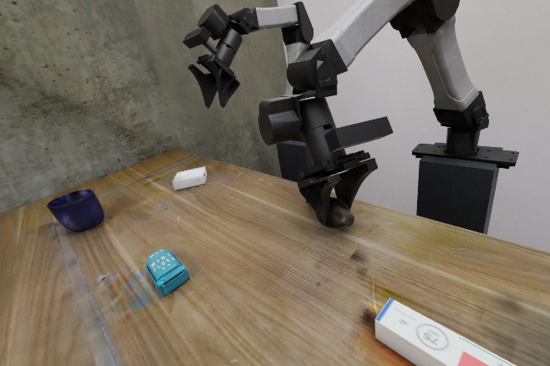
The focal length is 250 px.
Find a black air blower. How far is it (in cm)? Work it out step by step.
Location: (335, 212)
Edges: (338, 228), (343, 202)
Size in the image = √((343 - 338)² + (228 - 202)²) = 26 px
Real size ≈ 4.6 cm
Depth = focal length · real size / size in the image = 250 · 4.6 / 26 = 44.2 cm
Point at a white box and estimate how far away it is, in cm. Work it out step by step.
Location: (181, 180)
Edges: (172, 182), (207, 174)
Size in the image = √((207 - 172)² + (182 - 174)²) = 36 px
Real size ≈ 10.6 cm
Depth = focal length · real size / size in the image = 250 · 10.6 / 36 = 73.6 cm
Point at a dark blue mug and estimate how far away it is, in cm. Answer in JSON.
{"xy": [76, 209], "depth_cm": 57.9}
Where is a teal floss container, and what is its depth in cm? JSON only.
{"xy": [167, 262], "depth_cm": 39.7}
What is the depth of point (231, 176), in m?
0.749
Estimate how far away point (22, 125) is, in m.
0.816
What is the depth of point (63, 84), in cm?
86.9
